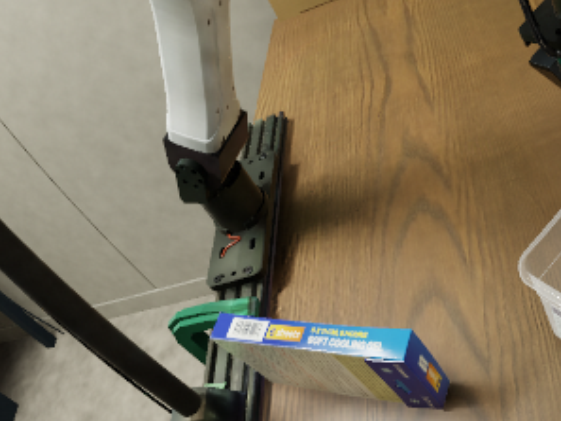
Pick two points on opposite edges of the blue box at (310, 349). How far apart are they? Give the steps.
True size ~ 18.9 cm
Edge pixels: (211, 332), (445, 374)
Apparent size = sqrt((445 - 211)**2 + (374 - 332)**2) = 238 px
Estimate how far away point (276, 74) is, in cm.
93.8
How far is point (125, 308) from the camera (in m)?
1.756
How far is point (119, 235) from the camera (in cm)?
152.4
